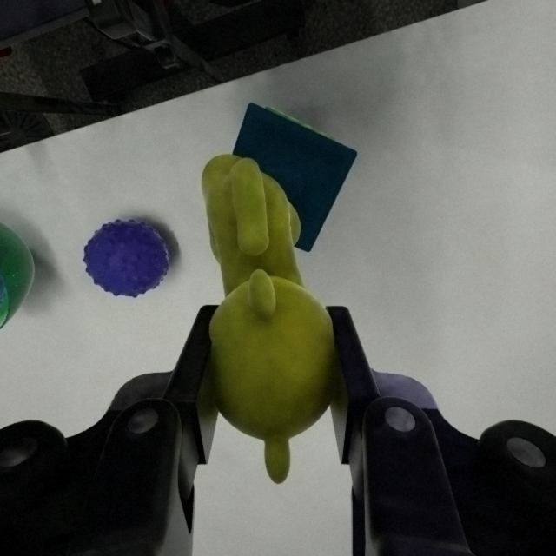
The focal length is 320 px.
Between the yellow toy near [275, 399] and the purple ball near [141, 247], how far is it?
[A] 615 millimeters
[B] 298 millimeters
B

How far does the camera sit from point [41, 323]?
[A] 666 millimeters
[B] 449 millimeters
B

How far is the purple ball near [141, 247] from me, looking through this camera?
[A] 328 millimeters
[B] 548 millimeters
[C] 196 millimeters
A

I want to know how far point [532, 111] is from the camera.
[A] 1135 millimeters
[B] 327 millimeters
[C] 610 millimeters
[D] 2113 millimeters
B

What's the distance to the yellow toy near [275, 399] from the camera position?
[A] 208 millimeters
[B] 102 millimeters
[C] 146 millimeters
[D] 71 millimeters
D

What's the depth of point [1, 402] in this frame?
[A] 517 millimeters
[B] 1606 millimeters
[C] 911 millimeters
A

